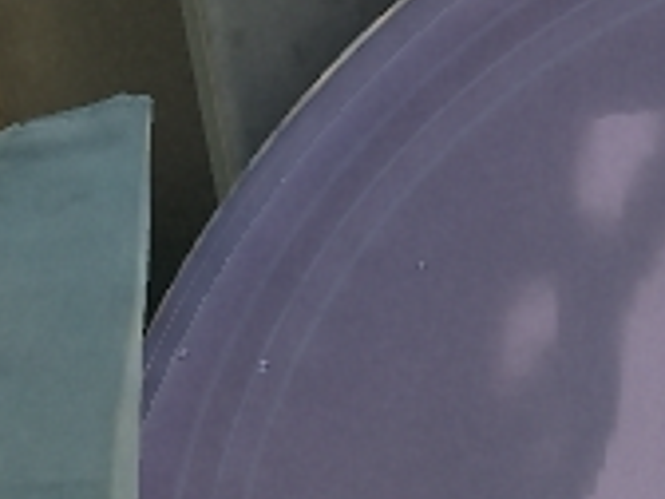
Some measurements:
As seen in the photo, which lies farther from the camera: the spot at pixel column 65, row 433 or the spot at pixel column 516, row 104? spot at pixel column 516, row 104
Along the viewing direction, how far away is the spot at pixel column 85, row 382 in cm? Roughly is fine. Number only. 11
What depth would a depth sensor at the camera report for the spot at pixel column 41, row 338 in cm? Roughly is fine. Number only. 11
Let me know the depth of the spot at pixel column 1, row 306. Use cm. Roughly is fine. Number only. 11
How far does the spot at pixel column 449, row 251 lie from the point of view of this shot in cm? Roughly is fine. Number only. 23
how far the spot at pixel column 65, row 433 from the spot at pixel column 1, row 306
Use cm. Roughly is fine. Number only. 1
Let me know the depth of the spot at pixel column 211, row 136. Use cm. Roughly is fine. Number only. 24
